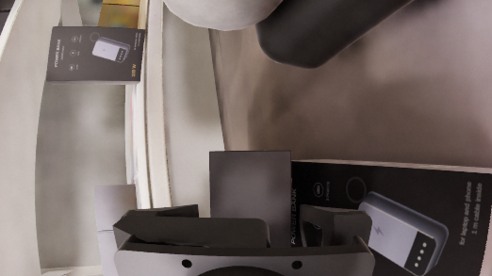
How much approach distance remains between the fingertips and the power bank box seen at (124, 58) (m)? About 0.284 metres, forward only.
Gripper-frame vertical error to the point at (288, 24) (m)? The gripper's vertical error to the point at (288, 24), expressed in its own frame, is 0.135 metres up.
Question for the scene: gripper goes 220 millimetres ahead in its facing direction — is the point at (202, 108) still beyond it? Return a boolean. true
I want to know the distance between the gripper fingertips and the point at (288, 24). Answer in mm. It measures 138 millimetres.
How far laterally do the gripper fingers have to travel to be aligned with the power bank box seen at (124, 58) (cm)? Estimate: 23.0 centimetres left.
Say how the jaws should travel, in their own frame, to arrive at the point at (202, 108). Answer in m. The gripper should go 0.096 metres left, 0.052 metres up and 0.329 metres forward.
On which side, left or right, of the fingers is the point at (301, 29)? Right!
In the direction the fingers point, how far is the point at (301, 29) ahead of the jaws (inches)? Looks like 0.2 inches.
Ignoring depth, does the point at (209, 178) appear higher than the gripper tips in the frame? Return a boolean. True.
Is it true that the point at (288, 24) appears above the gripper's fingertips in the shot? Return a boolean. True.
